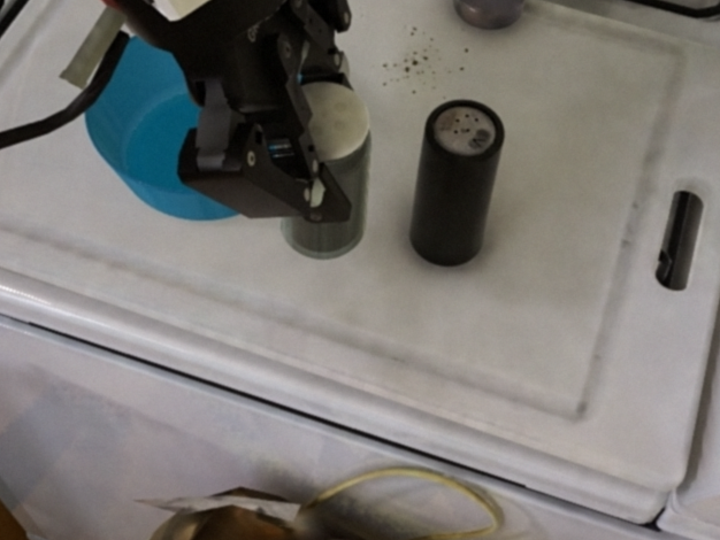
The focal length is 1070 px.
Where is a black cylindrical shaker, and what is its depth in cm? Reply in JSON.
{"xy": [443, 215], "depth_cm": 53.2}
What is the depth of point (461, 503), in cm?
61.3
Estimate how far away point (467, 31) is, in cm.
66.6
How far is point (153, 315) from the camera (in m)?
0.555
